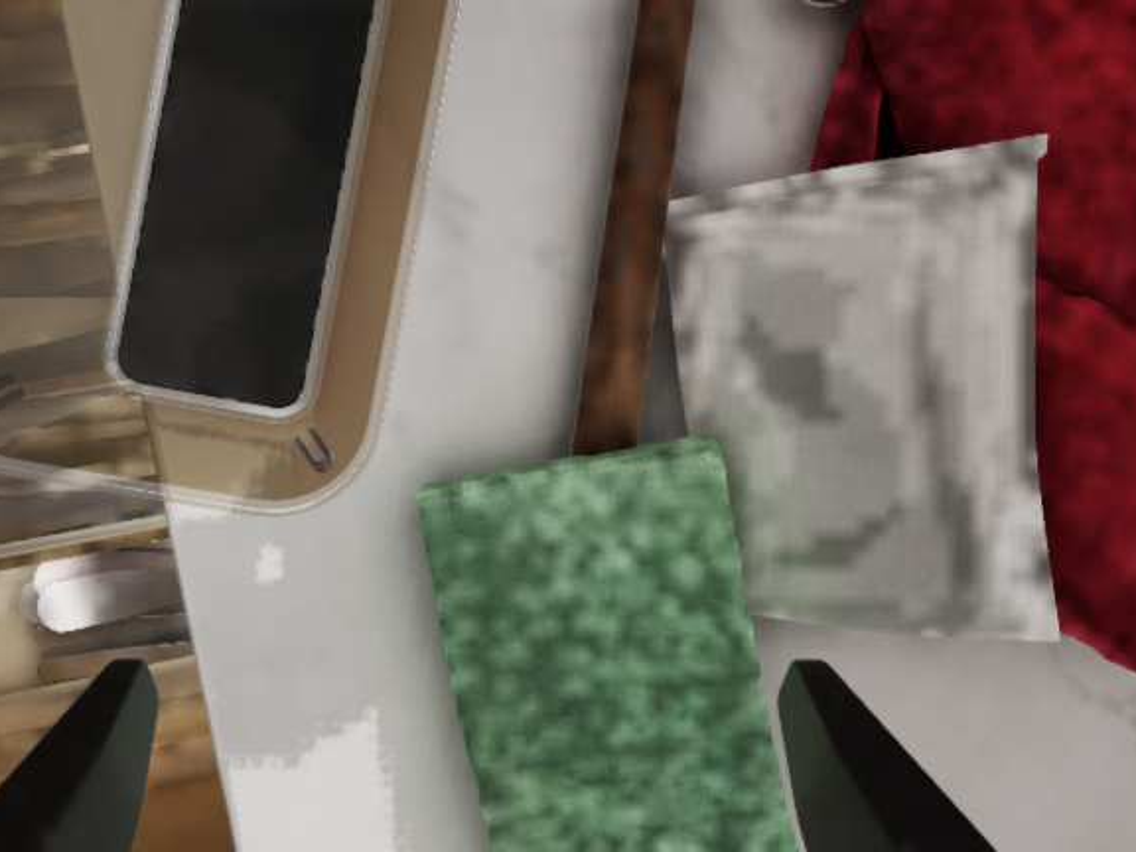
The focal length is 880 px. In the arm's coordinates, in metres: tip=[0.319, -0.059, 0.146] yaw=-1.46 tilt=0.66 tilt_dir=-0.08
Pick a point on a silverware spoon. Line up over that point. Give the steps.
Silverware spoon: at (131, 586)
Where the gripper would land: (408, 545)
Gap right in the picture ≈ -0.104 m
Gap up in the picture ≈ -0.046 m
Picture right, in the arm's axes = (cos(yaw), sin(yaw)) = (cos(-1.46), sin(-1.46)) = (0.111, -0.994)
Picture up, in the arm's axes = (-sin(yaw), cos(yaw)) = (0.994, 0.111)
Move = gap right × picture right + gap up × picture up = -0.104 × (0.111, -0.994) + (-0.046) × (0.994, 0.111) = (-0.057, 0.098) m
Target = tip + move = (0.319, -0.059) + (-0.057, 0.098) = (0.262, 0.039) m
Distance to move = √((-0.057)² + 0.098²) = 0.113 m
Lined up before moving (within 0.02 m)? 0.113 ≥ 0.02, so no
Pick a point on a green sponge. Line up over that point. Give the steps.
Green sponge: at (606, 649)
Where the gripper would land: (408, 545)
Gap right in the picture ≈ 0.042 m
Gap up in the picture ≈ -0.020 m
Picture right, in the arm's axes = (cos(yaw), sin(yaw)) = (cos(-1.46), sin(-1.46)) = (0.111, -0.994)
Picture up, in the arm's axes = (-sin(yaw), cos(yaw)) = (0.994, 0.111)
Move = gap right × picture right + gap up × picture up = 0.042 × (0.111, -0.994) + (-0.020) × (0.994, 0.111) = (-0.015, -0.044) m
Target = tip + move = (0.319, -0.059) + (-0.015, -0.044) = (0.304, -0.103) m
Distance to move = √((-0.015)² + (-0.044)²) = 0.046 m
Lined up before moving (within 0.02 m)? 0.046 ≥ 0.02, so no
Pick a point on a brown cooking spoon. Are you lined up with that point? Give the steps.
Brown cooking spoon: at (647, 107)
Where the gripper would land: (408, 545)
Gap right in the picture ≈ 0.056 m
Gap up in the picture ≈ 0.104 m
Picture right, in the arm's axes = (cos(yaw), sin(yaw)) = (cos(-1.46), sin(-1.46)) = (0.111, -0.994)
Picture up, in the arm's axes = (-sin(yaw), cos(yaw)) = (0.994, 0.111)
Move = gap right × picture right + gap up × picture up = 0.056 × (0.111, -0.994) + 0.104 × (0.994, 0.111) = (0.110, -0.044) m
Target = tip + move = (0.319, -0.059) + (0.110, -0.044) = (0.429, -0.103) m
Distance to move = √(0.110² + (-0.044)²) = 0.118 m
Lined up (within 0.02 m)? 0.118 ≥ 0.02, so no
